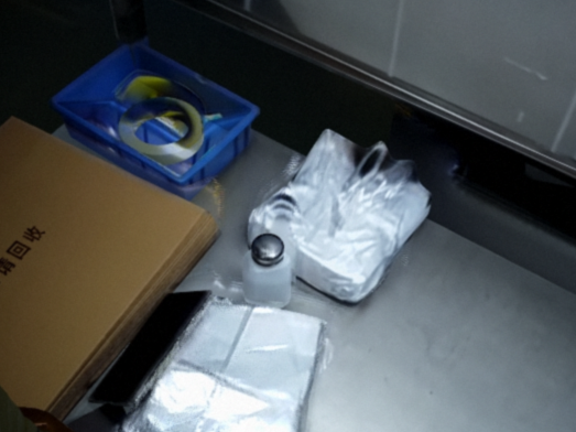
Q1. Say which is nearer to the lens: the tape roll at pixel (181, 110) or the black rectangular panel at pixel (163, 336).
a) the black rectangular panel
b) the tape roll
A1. a)

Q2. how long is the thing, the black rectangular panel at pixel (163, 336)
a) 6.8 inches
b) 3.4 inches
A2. a)

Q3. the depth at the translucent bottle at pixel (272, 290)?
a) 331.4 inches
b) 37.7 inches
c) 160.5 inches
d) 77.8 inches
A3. b)

